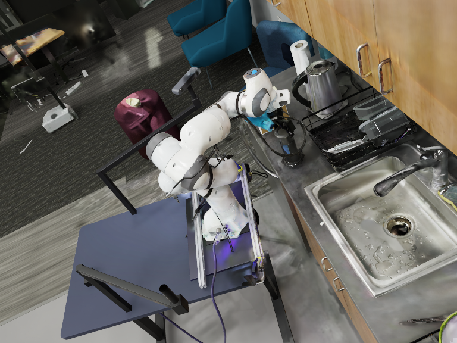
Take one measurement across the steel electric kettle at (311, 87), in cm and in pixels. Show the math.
Actual size: about 21.3 cm
Edge pixels: (294, 96), (336, 76)
Apparent size = sqrt((336 - 294)^2 + (96 - 76)^2) = 47 px
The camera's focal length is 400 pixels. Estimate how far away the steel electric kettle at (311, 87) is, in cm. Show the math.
Distance from the camera = focal length * actual size / apparent size = 400 * 21.3 / 47 = 181.3 cm
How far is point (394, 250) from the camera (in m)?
1.50
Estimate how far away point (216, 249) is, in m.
1.73
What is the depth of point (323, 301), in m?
2.22
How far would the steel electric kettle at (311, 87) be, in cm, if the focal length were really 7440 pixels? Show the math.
Distance from the camera = focal length * actual size / apparent size = 7440 * 21.3 / 47 = 3371.7 cm
